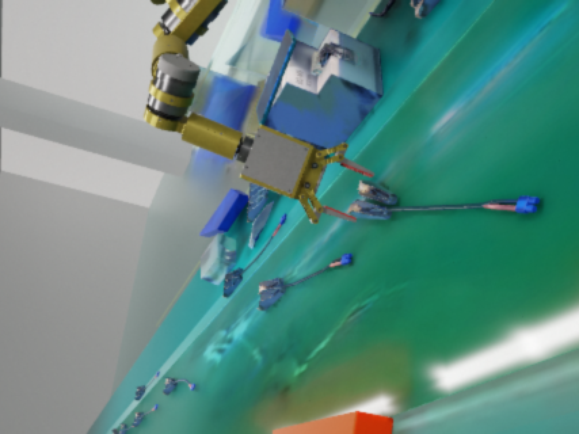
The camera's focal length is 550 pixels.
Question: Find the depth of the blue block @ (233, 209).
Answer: About 1736 millimetres.

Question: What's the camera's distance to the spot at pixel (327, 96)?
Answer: About 1013 millimetres.

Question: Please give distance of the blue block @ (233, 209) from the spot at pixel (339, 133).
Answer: About 712 millimetres.

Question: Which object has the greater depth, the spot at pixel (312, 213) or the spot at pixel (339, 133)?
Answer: The spot at pixel (339, 133).

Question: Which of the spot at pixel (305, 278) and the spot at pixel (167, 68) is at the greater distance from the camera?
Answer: The spot at pixel (305, 278).

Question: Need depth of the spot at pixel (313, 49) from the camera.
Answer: About 1073 millimetres.

